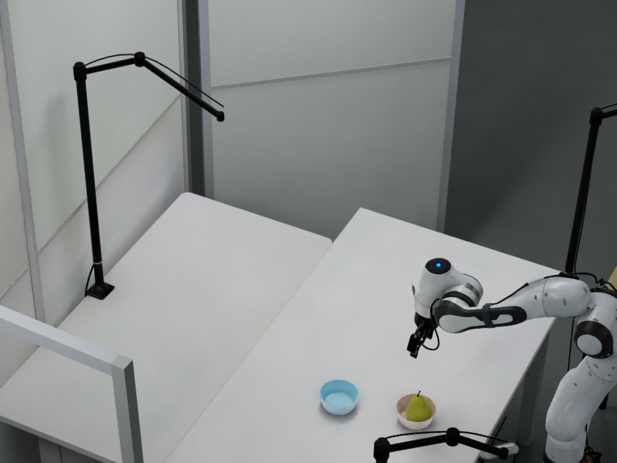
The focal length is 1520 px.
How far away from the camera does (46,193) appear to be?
15.082 feet

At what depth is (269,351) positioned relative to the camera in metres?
4.77

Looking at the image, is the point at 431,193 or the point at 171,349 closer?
the point at 171,349

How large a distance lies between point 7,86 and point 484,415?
1.70m

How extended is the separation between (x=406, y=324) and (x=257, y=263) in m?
0.57

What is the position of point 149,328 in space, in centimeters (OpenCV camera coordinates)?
(-50.8, 30.8, 484.7)

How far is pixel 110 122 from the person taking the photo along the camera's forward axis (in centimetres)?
486.9

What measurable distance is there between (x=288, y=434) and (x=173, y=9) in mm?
1515

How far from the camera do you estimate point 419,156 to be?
5.80 metres

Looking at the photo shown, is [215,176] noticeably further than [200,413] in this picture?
Yes

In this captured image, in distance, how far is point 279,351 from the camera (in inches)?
187.87

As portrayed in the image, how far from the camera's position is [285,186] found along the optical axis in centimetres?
573.5

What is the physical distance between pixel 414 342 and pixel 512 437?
4.365ft

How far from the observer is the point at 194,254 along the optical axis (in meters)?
5.13

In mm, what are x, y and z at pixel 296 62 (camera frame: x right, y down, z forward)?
(-44, -600, 5392)

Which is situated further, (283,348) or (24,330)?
(283,348)

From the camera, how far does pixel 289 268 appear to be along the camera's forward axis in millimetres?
5082

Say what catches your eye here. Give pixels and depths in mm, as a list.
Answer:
- blue bowl (334,396): 4616 mm
